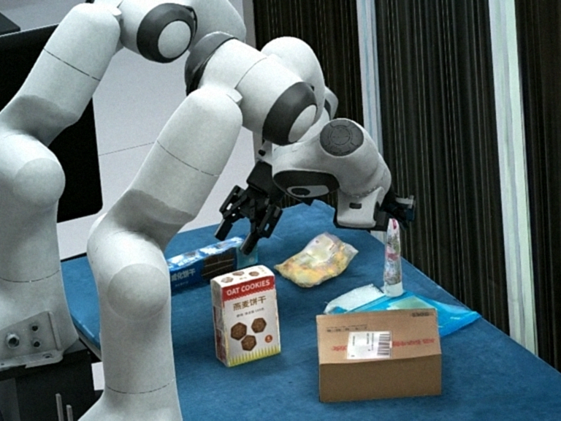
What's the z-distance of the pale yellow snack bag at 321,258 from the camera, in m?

4.60

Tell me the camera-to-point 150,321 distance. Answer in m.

3.79

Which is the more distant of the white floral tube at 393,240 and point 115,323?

white floral tube at 393,240

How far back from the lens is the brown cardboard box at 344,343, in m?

4.16

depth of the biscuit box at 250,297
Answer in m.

4.25

